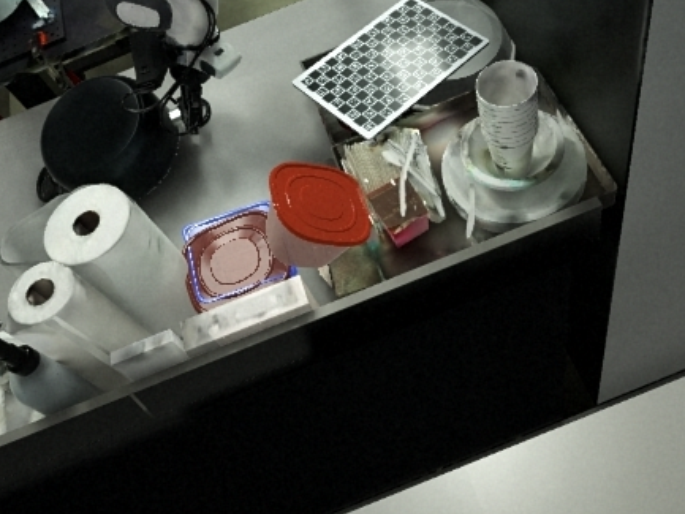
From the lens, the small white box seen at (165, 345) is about 1.030 metres away.
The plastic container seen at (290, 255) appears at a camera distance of 1.097 metres.
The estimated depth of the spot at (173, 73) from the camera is 1.284 metres.
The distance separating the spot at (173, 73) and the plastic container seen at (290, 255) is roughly 0.434 metres.
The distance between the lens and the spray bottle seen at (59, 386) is 1.069 metres.
